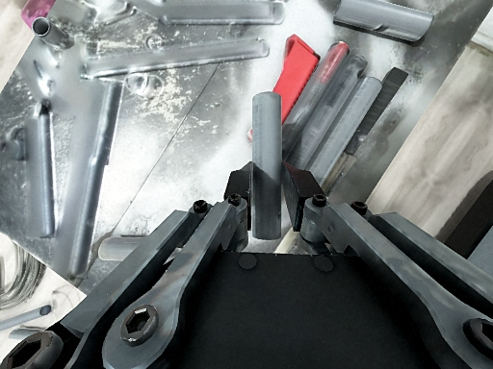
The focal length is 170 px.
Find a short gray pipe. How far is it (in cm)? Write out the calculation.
Location: (379, 13)
Endpoints: (337, 5), (427, 29)
Apparent span = √((427 - 337)² + (29 - 5)²) = 93 px
Physical span ≈ 9.3 cm
Depth = focal length × physical span / apparent span = 170 × 9.3 / 93 = 17.0 cm
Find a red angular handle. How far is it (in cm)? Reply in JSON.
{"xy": [291, 86], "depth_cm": 17.7}
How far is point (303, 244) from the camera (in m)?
0.074
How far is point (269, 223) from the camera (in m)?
0.117
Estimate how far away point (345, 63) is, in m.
0.177
